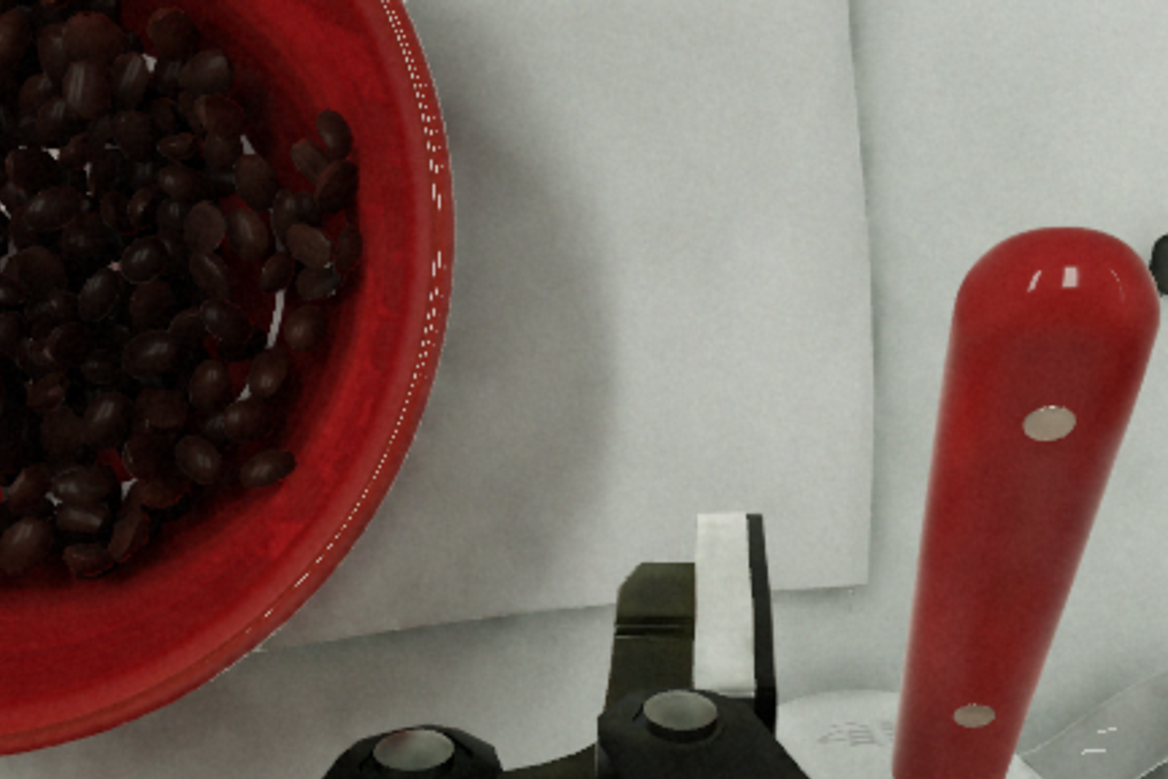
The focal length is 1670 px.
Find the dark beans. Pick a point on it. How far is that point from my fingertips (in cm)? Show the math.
Where the fingertips would meet: at (1028, 601), depth ≈ 16.6 cm
Dark beans: at (33, 201), depth ≈ 29.3 cm
Ahead = object depth − fingertip depth = 29.3 − 16.6 = 12.7 cm
Right of the fingertips ≈ -14.4 cm
Down from the fingertips ≈ -5.7 cm
Distance = √(ahead² + right² + down²) = √(12.7² + (-14.4)² + (-5.7)²) = 20.0 cm
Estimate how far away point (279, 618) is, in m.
0.257
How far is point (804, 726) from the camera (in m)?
0.281
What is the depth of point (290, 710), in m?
0.318
